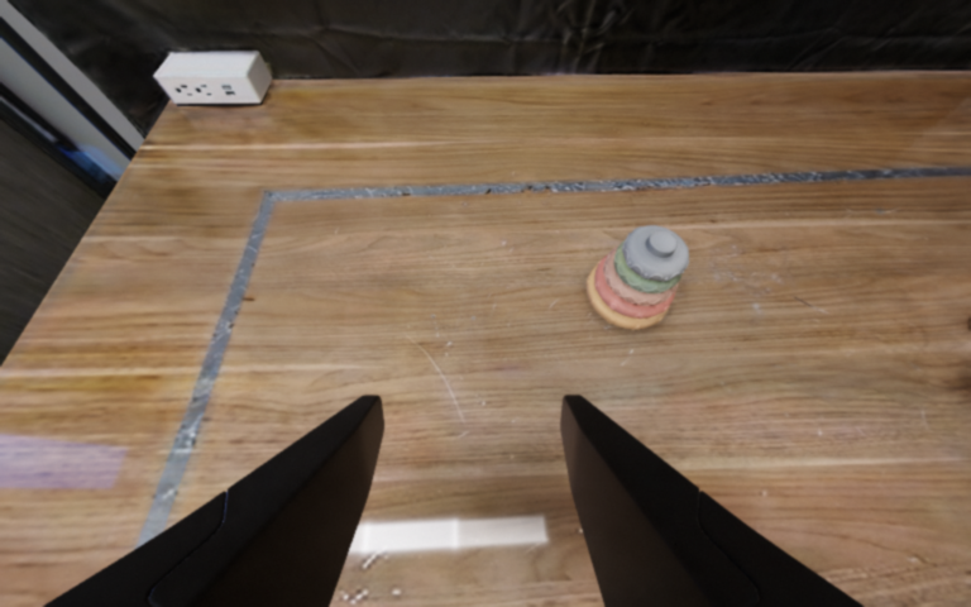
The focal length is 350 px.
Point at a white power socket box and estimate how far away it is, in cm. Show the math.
Position in the image: (213, 85)
Edge pixels: (212, 52), (212, 105)
Apparent span = 105 − 52 = 53 px
Real span ≈ 8.1 cm
Distance = focal length × real span / apparent span = 350 × 8.1 / 53 = 53.5 cm
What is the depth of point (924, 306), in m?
0.41
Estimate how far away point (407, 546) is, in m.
0.30
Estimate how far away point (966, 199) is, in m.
0.48
